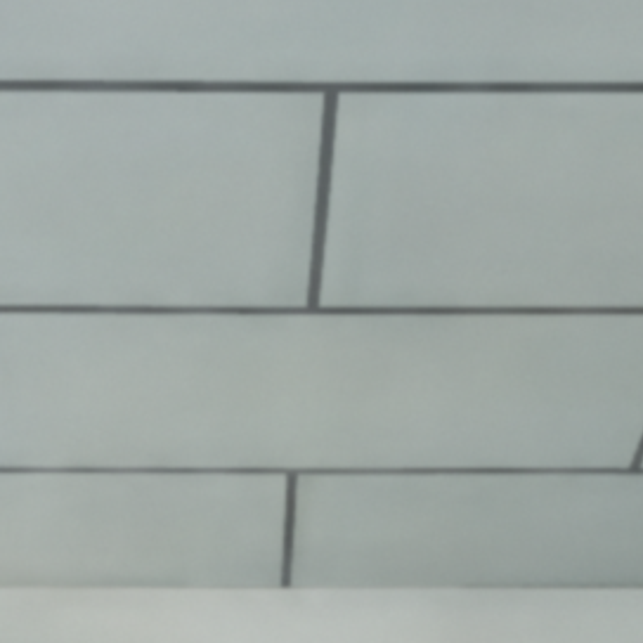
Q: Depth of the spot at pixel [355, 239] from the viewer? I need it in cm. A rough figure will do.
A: 16 centimetres
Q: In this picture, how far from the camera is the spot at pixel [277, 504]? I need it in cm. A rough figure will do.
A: 21 centimetres
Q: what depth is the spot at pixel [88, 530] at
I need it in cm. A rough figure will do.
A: 21 centimetres
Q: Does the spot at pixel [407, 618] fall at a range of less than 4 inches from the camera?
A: No
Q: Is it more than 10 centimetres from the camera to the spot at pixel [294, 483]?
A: Yes
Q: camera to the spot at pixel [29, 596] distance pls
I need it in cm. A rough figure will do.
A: 22 centimetres
